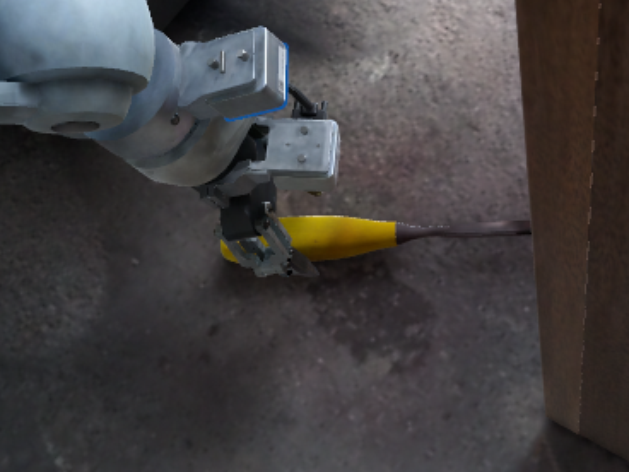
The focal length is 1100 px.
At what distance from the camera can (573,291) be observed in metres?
0.522

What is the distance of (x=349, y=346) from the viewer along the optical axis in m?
0.847

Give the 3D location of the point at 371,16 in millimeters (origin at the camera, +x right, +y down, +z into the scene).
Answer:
(50, -189, 956)

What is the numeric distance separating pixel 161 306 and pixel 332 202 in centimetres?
16.3

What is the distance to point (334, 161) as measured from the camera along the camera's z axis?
2.330 ft

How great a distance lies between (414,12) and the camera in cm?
94.9

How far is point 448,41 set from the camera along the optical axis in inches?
36.66

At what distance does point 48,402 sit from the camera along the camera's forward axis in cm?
87.6

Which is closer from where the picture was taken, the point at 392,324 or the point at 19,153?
the point at 392,324

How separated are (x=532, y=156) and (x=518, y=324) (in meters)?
0.427

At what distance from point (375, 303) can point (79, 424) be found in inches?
9.94

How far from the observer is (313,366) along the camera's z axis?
0.846m

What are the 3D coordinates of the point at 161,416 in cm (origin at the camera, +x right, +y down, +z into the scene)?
(-12.0, 14.1, 85.4)

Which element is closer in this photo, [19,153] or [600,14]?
[600,14]

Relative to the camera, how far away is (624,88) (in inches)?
13.23

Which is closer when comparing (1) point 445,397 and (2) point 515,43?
(1) point 445,397

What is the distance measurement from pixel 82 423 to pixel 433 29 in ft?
1.430
